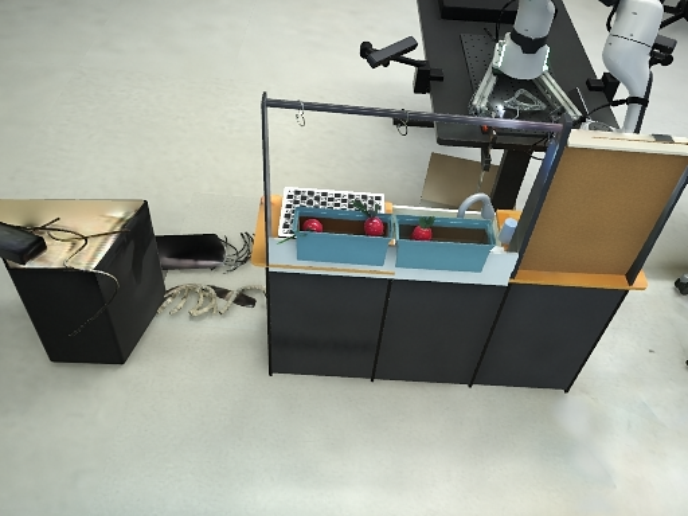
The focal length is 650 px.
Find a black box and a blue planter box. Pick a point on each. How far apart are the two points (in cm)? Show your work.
Black box: at (100, 285), depth ≈ 189.5 cm
Blue planter box: at (456, 245), depth ≈ 166.1 cm
Offset across the image ≈ 100.8 cm
Depth offset = 189.5 − 166.1 = 23.4 cm
Total distance = √(offset across the image² + depth offset²) = √(100.8² + 23.4²) = 103.5 cm
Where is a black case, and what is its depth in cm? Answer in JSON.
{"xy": [167, 245], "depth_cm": 253.2}
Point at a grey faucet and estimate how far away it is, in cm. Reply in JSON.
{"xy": [487, 208], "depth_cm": 176.0}
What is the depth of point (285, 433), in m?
2.065
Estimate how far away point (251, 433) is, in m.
2.056
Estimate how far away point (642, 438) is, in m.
2.143
